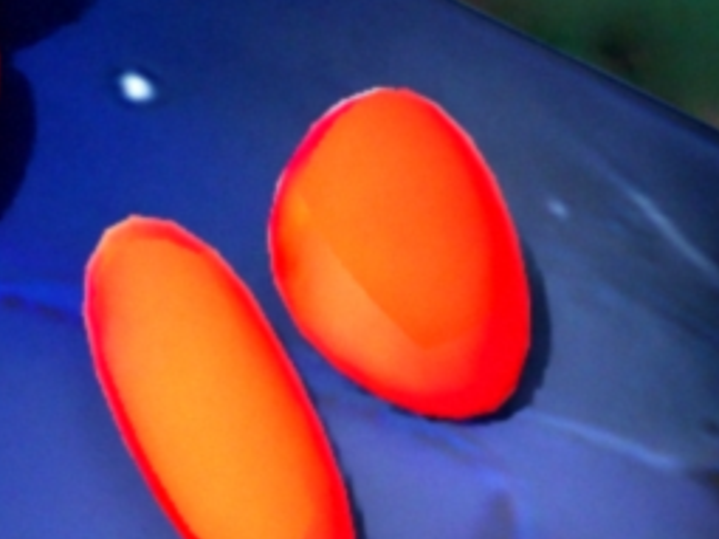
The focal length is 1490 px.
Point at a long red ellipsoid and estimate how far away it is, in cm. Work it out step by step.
Location: (156, 334)
Opposite edges: (138, 470), (304, 387)
Apparent span = √((304 - 138)² + (470 - 387)²) = 186 px
True span ≈ 4.1 cm
Distance from the camera = focal length × true span / apparent span = 1490 × 4.1 / 186 = 32.8 cm
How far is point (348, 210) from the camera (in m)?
0.321
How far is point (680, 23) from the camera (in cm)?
146.3
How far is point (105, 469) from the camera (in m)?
0.326
